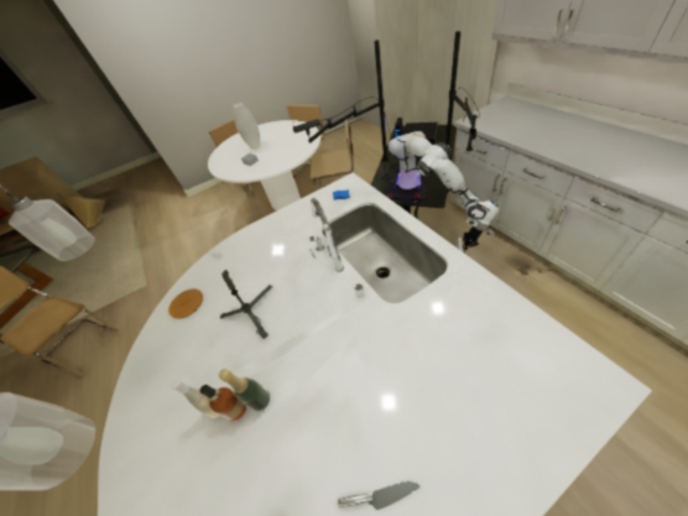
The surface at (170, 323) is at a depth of 1.56 m.
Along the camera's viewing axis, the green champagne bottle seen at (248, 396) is 1.09 m out.
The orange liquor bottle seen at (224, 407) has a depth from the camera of 1.09 m.
